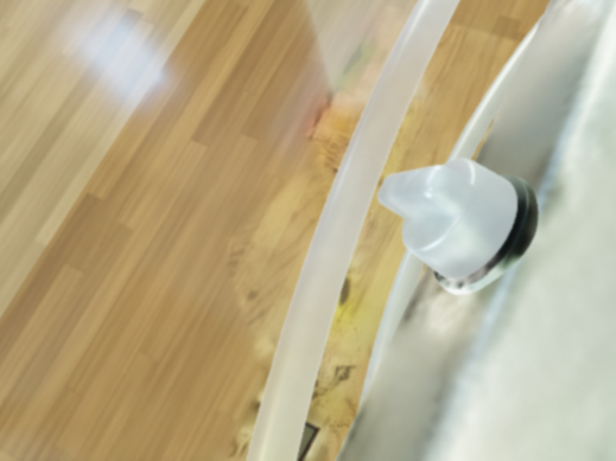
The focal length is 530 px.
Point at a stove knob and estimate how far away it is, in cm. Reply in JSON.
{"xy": [444, 234], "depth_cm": 17.4}
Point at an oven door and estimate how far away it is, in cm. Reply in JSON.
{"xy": [299, 360], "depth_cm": 26.3}
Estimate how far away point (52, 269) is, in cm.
125.4
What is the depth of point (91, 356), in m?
1.170
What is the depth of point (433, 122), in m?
1.220
